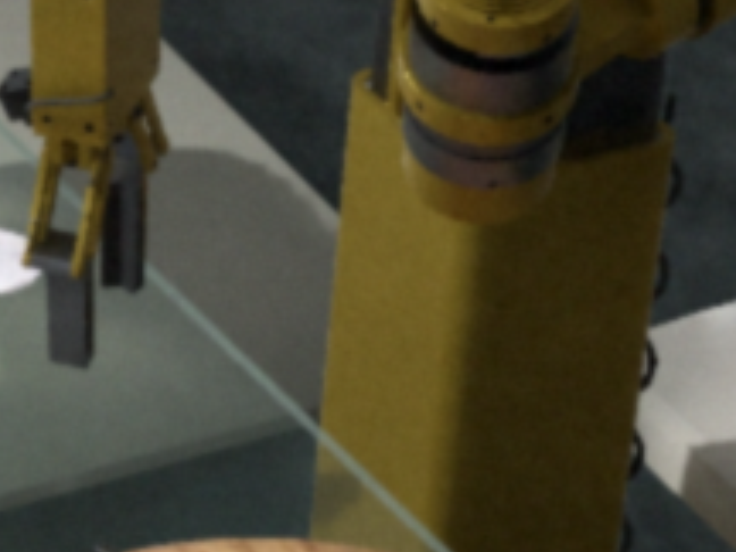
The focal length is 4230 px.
I need to know if the surface at (x=601, y=543) is closer than 4 feet to the camera.
[A] Yes
[B] No
B
Which of these is closer to the viewer: the surface at (x=574, y=318) or the surface at (x=427, y=15)?
[A] the surface at (x=574, y=318)
[B] the surface at (x=427, y=15)
B
Say how far the surface at (x=601, y=543) is from the surface at (x=574, y=318).
[A] 0.6 feet
[B] 0.9 feet
[C] 0.4 feet
[D] 0.3 feet
A
the surface at (x=611, y=325) vs the surface at (x=485, y=189), which is further away
[A] the surface at (x=485, y=189)
[B] the surface at (x=611, y=325)
B
Report the depth value at the surface at (x=393, y=250).
[A] 2.6 feet
[B] 1.4 feet
[C] 8.9 feet
[D] 4.9 feet
C
At what distance from the camera does the surface at (x=393, y=376) appear?
[A] 4.5 feet
[B] 9.0 feet
B
